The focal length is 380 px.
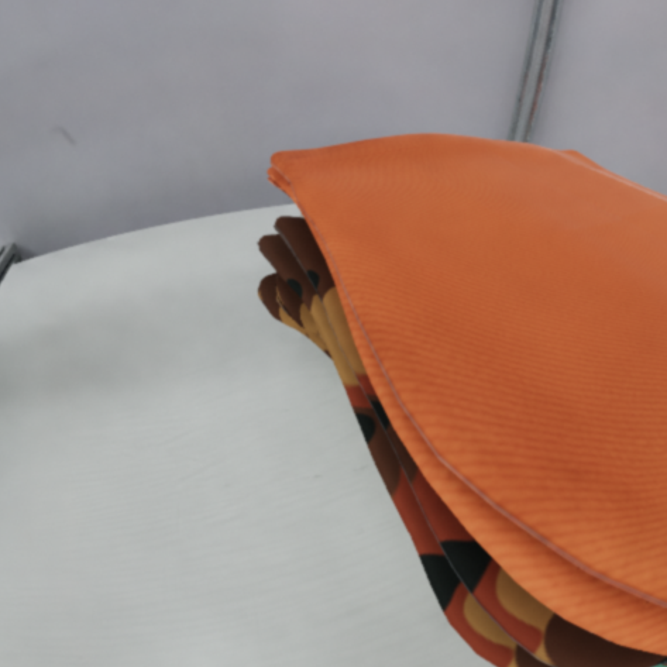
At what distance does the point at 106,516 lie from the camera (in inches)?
6.41

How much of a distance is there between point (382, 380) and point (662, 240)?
147 mm

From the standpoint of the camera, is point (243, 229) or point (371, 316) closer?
point (371, 316)

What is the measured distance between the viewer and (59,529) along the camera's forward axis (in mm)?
152

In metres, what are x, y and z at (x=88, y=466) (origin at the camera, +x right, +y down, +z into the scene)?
(-0.148, 0.078, 0.183)

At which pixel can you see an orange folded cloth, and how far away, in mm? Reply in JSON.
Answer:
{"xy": [584, 346], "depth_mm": 68}

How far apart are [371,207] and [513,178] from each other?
0.09 metres

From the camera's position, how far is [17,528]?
0.479 ft

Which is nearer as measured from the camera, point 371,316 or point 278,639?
point 371,316

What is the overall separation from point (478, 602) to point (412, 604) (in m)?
0.11

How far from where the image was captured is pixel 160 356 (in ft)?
0.81

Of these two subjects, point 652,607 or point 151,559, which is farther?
point 151,559

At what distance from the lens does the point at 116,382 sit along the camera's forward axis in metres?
0.23

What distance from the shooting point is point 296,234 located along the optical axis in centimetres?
14.5

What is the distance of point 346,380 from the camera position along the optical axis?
0.11m

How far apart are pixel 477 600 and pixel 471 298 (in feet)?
0.22

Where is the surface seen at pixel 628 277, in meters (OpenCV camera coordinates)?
(0.089, -0.017, 0.089)

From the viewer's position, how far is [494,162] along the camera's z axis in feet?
0.57
